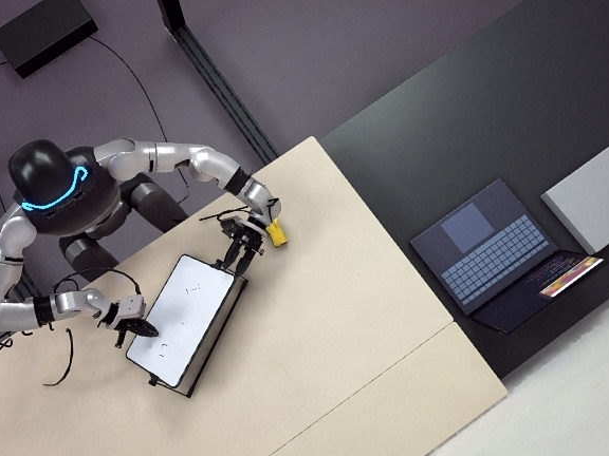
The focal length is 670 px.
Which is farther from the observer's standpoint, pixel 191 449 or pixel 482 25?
pixel 482 25

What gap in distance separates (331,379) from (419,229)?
19.01 inches

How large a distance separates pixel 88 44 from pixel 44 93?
0.857 ft

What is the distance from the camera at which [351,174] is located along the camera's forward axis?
1844 mm

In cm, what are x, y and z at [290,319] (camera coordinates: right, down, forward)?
(-3.5, 22.3, 162.8)

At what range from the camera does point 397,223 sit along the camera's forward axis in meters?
1.82

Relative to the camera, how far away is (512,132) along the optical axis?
74.01 inches

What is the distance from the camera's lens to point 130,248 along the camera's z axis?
2.44 m

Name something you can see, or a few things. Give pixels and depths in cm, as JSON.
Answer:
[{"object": "white box", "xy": [586, 202], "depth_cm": 179.1}, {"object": "whiteboard", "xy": [188, 284], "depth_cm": 159.3}]

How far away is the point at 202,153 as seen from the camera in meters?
1.48

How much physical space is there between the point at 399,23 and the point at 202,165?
1495 mm

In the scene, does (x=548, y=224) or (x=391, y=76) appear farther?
(x=391, y=76)

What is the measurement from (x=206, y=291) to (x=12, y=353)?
0.51 metres

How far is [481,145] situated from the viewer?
187.0cm

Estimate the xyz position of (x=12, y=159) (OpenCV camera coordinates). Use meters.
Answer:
(-0.541, -0.126, 1.210)

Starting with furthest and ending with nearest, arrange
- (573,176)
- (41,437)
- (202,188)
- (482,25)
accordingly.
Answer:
(482,25) > (202,188) > (573,176) > (41,437)

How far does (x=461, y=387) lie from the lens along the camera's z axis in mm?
1600

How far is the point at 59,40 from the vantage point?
99.66 inches
